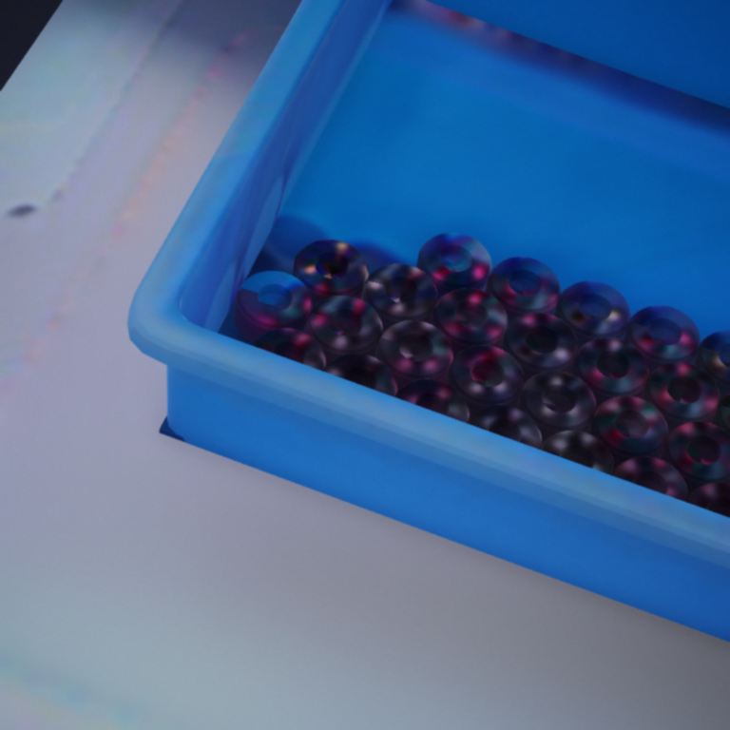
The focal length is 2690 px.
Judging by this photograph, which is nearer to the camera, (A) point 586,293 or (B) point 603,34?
(A) point 586,293

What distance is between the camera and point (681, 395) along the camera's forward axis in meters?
1.24

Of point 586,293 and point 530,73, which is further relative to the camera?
point 530,73

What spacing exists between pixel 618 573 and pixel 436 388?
12.4 cm

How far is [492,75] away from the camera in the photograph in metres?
1.37

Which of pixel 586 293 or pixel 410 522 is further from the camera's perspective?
pixel 586 293

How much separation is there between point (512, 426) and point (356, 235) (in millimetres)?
138

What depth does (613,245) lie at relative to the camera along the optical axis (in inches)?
51.52

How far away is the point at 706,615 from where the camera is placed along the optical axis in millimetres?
1164

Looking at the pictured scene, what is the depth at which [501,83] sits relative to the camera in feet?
4.49

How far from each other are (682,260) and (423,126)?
14.7 cm

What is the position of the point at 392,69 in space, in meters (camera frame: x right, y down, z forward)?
(0.014, -0.150, 1.364)

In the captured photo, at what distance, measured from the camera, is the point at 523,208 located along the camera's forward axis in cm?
131.6

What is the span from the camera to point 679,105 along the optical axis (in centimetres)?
137.6

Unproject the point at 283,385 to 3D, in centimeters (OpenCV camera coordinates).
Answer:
(-3.4, 0.8, 111.8)

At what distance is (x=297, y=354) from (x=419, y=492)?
0.10 meters

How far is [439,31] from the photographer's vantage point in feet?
4.55
